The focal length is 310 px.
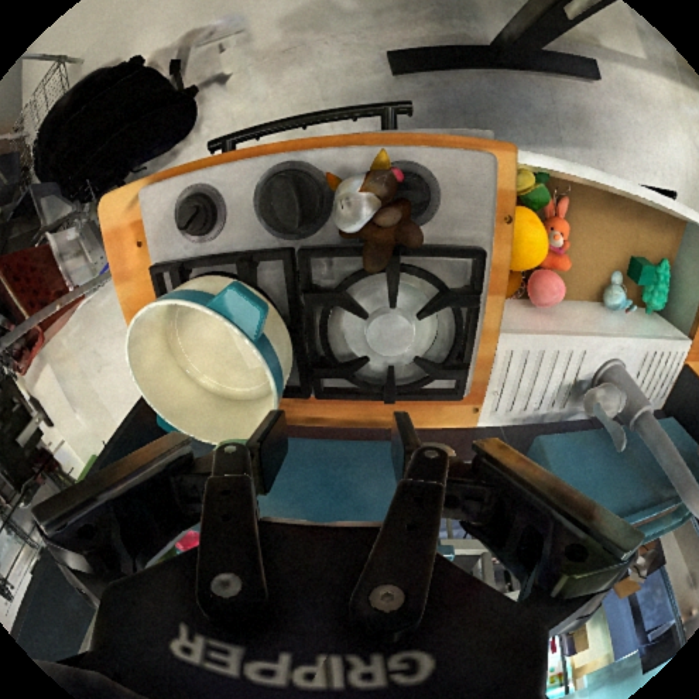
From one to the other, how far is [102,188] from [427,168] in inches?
38.86

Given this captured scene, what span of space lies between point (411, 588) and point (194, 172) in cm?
26.7

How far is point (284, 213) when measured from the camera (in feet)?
0.604

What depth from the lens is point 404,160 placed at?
0.178 metres

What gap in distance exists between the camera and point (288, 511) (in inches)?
7.72

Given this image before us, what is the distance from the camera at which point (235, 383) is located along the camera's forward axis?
262 mm

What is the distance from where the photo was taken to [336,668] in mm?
26

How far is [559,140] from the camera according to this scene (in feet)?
1.799

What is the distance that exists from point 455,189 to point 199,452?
305mm

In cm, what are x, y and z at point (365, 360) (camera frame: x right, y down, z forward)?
(1.2, 0.9, 24.1)

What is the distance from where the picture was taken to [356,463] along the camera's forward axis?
0.241m

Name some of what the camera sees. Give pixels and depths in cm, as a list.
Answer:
- backpack (105,144): 51.4 cm
- tap spout (665,461): 14.9 cm
- light blue plush toy (619,297): 28.5 cm
- black oven handle (393,108): 21.2 cm
- pink toy peach (547,290): 27.7 cm
- brown toy (365,195): 15.5 cm

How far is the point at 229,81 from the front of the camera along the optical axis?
55.0 centimetres

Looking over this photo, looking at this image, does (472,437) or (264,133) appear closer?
(264,133)

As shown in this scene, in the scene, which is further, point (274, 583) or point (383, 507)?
point (383, 507)

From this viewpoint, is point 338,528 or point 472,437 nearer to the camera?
point 338,528

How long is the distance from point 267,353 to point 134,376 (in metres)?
0.119

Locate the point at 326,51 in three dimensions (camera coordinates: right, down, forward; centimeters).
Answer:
(-5.8, -74.6, 50.5)
